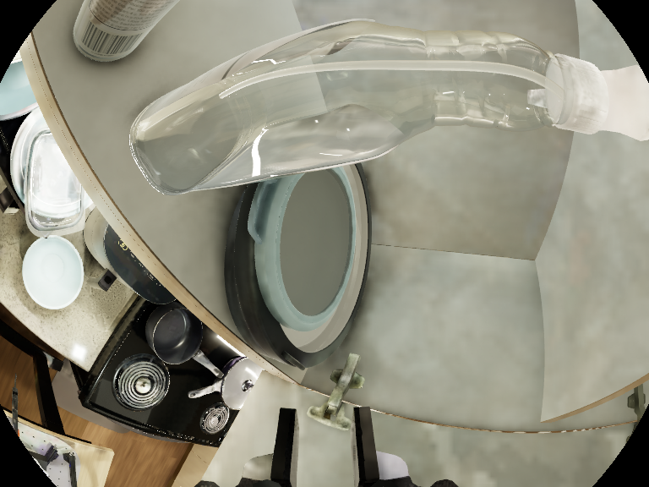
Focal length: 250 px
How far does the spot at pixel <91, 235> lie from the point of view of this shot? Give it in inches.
15.9in.
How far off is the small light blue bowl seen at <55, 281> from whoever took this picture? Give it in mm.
383mm.
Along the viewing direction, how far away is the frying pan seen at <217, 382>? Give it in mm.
828mm.
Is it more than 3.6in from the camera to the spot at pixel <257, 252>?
Yes.
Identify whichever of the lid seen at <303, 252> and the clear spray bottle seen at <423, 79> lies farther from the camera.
The lid.
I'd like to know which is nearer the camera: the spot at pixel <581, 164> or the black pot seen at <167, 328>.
The spot at pixel <581, 164>.
